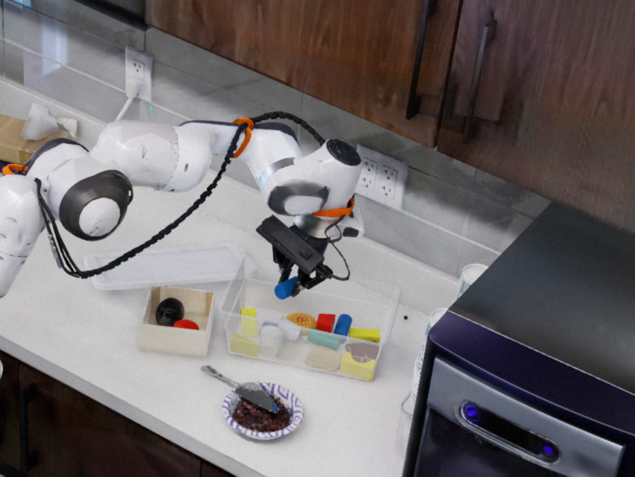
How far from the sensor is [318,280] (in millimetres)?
2663

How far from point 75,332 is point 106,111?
63.7 centimetres

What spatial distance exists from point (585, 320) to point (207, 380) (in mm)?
800

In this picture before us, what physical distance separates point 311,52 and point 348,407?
70.6 centimetres

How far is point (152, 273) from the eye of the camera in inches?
114.93

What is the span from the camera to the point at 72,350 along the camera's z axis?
278.4cm

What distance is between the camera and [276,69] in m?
2.48

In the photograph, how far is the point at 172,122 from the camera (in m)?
3.16

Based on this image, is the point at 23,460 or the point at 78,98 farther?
the point at 78,98

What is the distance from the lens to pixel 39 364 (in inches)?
109.19

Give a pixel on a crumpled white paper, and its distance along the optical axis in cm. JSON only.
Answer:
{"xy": [45, 119], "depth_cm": 321.8}

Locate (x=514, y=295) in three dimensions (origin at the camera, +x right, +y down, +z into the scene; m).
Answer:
(0.318, 0.092, 2.322)

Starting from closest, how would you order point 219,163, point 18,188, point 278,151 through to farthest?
1. point 18,188
2. point 278,151
3. point 219,163

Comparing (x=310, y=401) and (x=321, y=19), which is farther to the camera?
(x=310, y=401)

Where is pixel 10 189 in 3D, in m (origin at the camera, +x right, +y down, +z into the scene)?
(-0.476, -0.075, 2.231)

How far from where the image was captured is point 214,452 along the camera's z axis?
2603mm

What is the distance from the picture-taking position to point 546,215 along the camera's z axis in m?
2.53

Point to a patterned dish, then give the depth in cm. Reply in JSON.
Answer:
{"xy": [272, 423], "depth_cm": 264.4}

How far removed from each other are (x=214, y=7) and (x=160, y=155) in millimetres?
335
